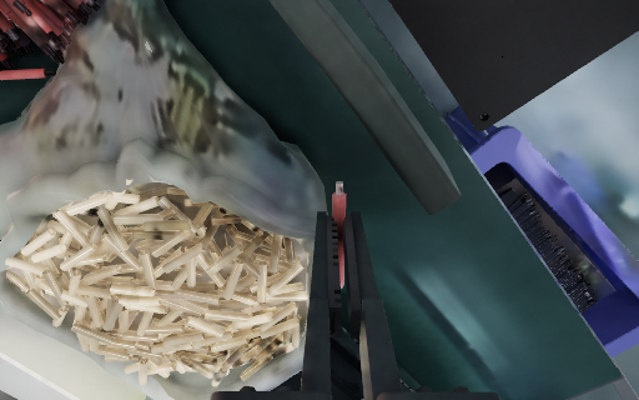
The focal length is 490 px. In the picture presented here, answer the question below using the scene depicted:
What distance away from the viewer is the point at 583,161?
1.123 metres

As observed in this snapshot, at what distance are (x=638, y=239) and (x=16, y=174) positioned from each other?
4.571ft

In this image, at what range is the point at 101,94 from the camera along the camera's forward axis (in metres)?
0.212

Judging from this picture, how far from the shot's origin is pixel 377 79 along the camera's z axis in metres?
0.217

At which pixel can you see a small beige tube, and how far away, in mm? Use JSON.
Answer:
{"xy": [40, 303], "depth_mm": 247}

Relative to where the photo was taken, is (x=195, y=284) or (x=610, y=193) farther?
(x=610, y=193)

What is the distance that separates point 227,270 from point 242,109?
81 mm

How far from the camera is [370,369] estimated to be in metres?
0.120

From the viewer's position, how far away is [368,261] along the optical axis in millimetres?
163

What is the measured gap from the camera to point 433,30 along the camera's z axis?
64.4cm

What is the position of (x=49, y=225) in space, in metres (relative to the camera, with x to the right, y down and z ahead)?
(-0.129, 0.012, 0.234)

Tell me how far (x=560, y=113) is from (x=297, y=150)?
0.974 meters

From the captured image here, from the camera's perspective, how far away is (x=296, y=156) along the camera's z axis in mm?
250

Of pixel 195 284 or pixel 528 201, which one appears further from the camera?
pixel 528 201

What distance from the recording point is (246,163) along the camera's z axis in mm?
227

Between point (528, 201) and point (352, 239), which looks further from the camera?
point (528, 201)

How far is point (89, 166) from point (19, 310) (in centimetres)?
10.4

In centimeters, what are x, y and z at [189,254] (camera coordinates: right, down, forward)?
(-5.8, 2.4, 22.0)
